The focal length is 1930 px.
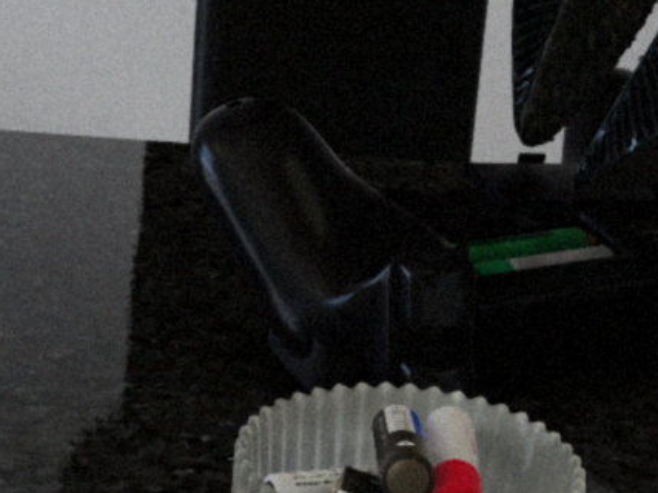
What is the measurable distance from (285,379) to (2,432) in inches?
3.12

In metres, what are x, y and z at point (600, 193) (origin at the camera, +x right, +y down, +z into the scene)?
(0.068, -0.013, 0.483)

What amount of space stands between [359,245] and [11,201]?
0.168 m

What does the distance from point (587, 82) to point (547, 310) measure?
61mm

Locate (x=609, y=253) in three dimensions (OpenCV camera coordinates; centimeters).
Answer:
(7.5, 0.2, 51.6)

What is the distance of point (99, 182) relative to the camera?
64.0cm

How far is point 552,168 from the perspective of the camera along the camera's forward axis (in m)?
0.501

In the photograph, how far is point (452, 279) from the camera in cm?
46.3

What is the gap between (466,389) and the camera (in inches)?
18.59

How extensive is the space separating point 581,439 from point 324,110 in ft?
1.754

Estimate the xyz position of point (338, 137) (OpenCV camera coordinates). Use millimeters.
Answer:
(5, -56, 1002)

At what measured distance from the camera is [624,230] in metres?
0.521

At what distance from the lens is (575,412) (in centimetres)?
49.6

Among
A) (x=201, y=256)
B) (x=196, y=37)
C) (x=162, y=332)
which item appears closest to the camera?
(x=162, y=332)

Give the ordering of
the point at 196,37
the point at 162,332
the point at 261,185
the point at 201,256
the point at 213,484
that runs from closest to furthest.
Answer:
the point at 213,484, the point at 261,185, the point at 162,332, the point at 201,256, the point at 196,37

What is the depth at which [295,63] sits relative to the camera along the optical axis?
3.242 feet

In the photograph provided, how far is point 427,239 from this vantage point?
0.497 metres

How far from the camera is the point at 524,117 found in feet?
1.645

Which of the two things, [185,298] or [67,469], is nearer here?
[67,469]

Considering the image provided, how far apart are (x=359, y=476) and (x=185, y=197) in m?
0.271

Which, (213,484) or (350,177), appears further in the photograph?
(350,177)

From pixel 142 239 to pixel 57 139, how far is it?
10.4 cm

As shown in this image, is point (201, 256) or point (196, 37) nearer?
point (201, 256)
